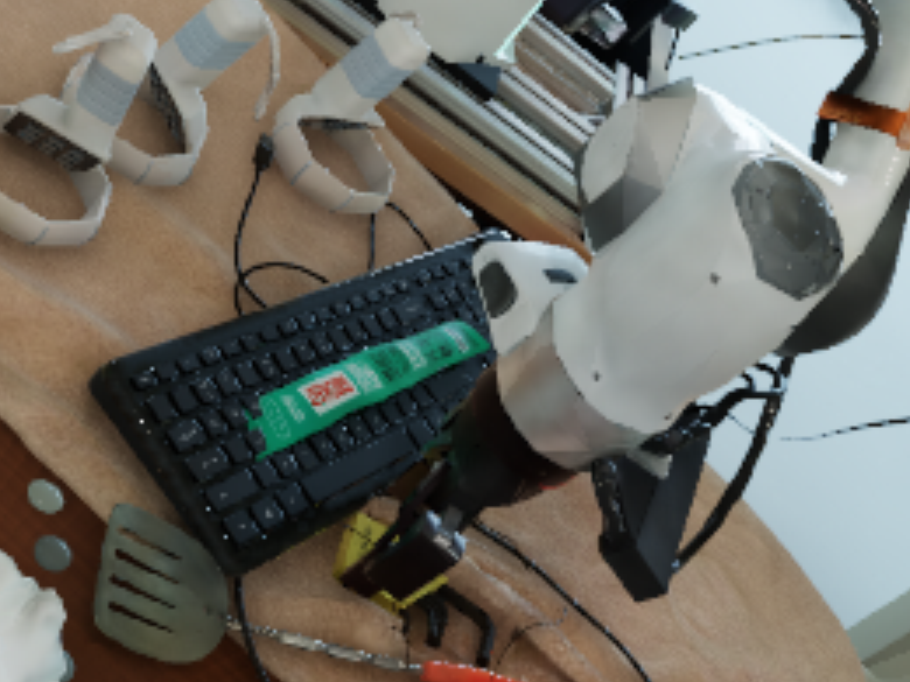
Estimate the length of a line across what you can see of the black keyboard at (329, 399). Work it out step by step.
True span ≈ 14.3 cm
Opposite edges: (294, 297), (366, 507)
Apparent span = √((366 − 294)² + (507 − 297)²) = 222 px
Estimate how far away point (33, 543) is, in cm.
80.5
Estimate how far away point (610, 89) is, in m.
1.557
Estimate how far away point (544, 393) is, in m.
0.786
